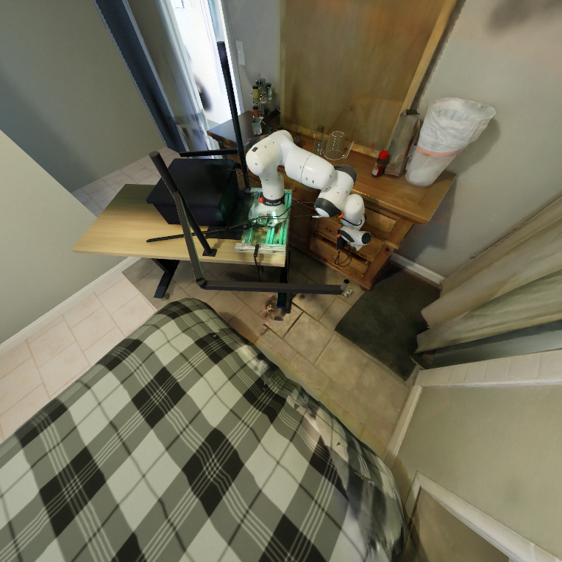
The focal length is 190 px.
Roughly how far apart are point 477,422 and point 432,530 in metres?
0.471

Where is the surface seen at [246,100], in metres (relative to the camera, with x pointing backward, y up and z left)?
(-1.704, 1.623, 0.317)

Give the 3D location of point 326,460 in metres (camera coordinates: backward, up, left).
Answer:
(-0.644, -0.614, -0.151)

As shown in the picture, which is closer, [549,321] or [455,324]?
[549,321]

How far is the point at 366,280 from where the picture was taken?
5.412 feet

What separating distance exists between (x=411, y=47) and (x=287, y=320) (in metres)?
1.702

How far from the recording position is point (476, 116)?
896 mm

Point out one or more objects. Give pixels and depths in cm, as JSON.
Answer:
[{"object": "clear container", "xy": [333, 153], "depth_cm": 123.8}, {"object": "white bin liner", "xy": [449, 115], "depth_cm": 95.3}]

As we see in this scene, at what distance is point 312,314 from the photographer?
163.5 cm

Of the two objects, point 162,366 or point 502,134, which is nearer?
point 162,366

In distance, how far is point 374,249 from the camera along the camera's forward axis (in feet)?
4.444

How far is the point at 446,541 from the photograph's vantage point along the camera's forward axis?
752 mm

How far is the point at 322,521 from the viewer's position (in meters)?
0.539

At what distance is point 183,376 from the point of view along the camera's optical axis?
2.423 feet

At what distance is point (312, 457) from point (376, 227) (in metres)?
1.215

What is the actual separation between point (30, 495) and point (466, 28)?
93.33 inches

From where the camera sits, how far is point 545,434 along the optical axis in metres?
0.585

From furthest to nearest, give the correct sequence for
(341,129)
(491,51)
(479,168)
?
1. (341,129)
2. (479,168)
3. (491,51)
